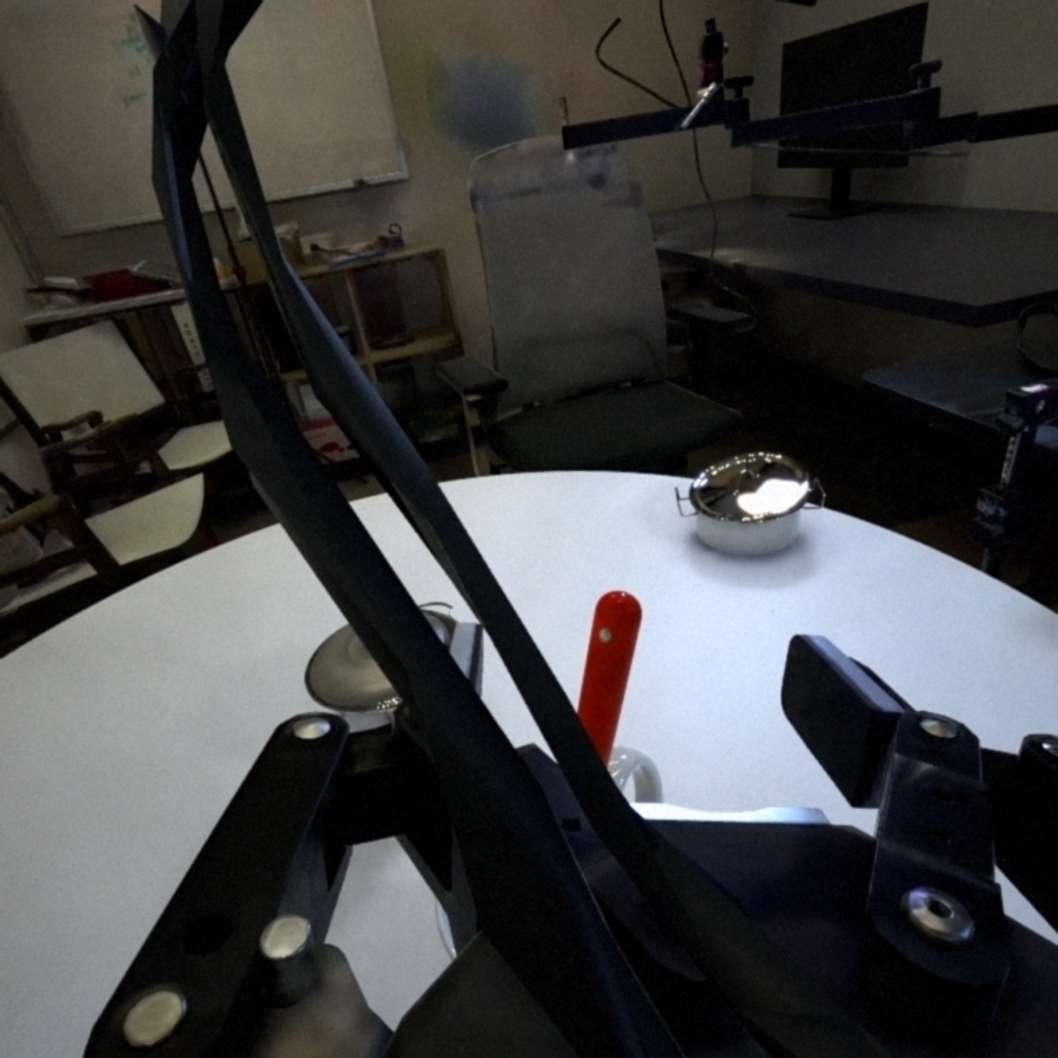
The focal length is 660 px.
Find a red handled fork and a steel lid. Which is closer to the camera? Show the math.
Red handled fork: pixel (615, 648), depth ~ 24.4 cm
Steel lid: pixel (734, 482), depth ~ 58.5 cm
Compare the depths: 24.4 < 58.5
Closer: red handled fork
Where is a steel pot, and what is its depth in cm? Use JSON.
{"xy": [743, 543], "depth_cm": 56.2}
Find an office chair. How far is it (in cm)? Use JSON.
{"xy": [586, 272], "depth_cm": 148.5}
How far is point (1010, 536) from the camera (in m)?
0.523
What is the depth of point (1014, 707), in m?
0.396
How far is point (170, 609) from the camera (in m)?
0.628
